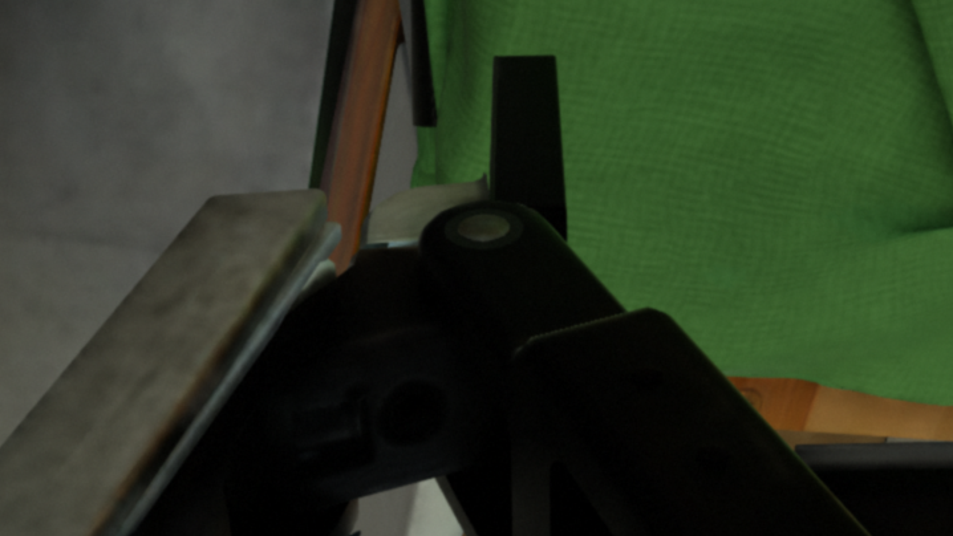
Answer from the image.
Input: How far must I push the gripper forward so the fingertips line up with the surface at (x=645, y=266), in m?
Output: About 0.069 meters
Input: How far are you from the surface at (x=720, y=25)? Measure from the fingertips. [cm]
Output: About 7.6 centimeters
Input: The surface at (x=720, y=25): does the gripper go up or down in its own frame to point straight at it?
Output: Down
